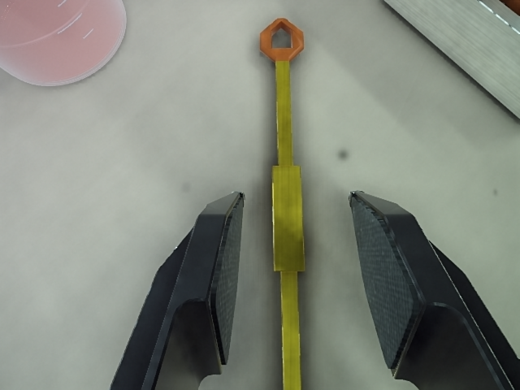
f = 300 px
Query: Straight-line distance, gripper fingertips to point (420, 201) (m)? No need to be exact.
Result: Approximately 0.06 meters.
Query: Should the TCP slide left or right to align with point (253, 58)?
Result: Left.
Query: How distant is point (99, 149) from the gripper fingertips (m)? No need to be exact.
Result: Approximately 0.09 meters.
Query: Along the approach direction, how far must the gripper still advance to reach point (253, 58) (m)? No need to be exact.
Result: Approximately 0.07 meters.
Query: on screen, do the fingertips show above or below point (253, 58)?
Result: Below.
